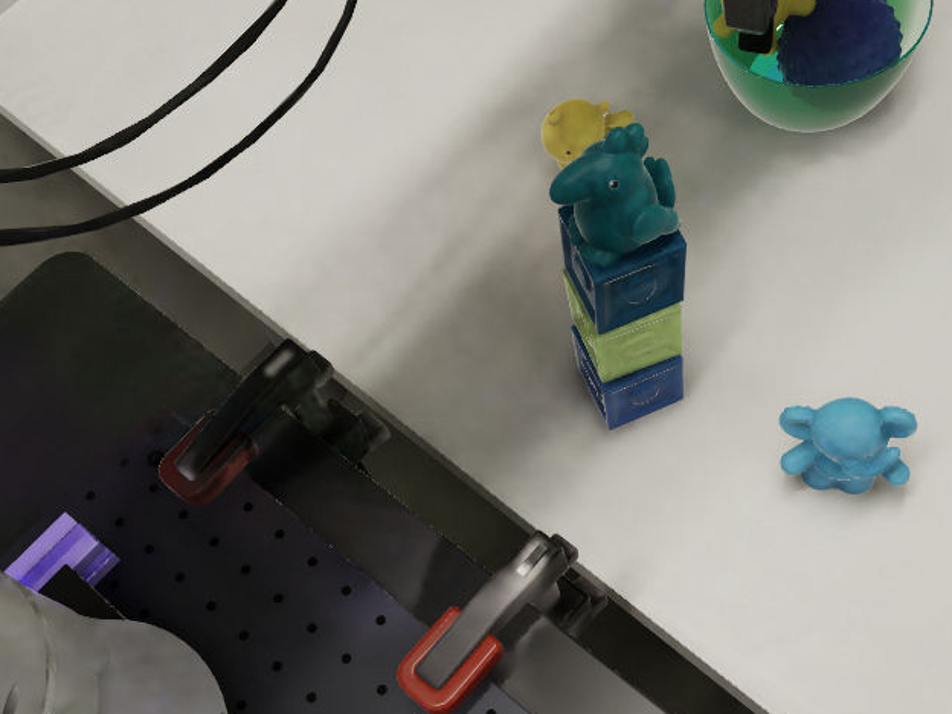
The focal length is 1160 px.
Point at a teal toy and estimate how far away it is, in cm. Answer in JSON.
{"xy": [601, 189], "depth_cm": 57.8}
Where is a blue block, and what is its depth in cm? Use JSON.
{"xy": [640, 398], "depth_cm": 73.6}
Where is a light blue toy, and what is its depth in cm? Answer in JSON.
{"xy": [847, 440], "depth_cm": 64.7}
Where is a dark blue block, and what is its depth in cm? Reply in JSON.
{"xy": [644, 278], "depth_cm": 63.3}
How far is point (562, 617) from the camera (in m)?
0.63
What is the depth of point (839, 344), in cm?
76.6
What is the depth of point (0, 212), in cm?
110.6
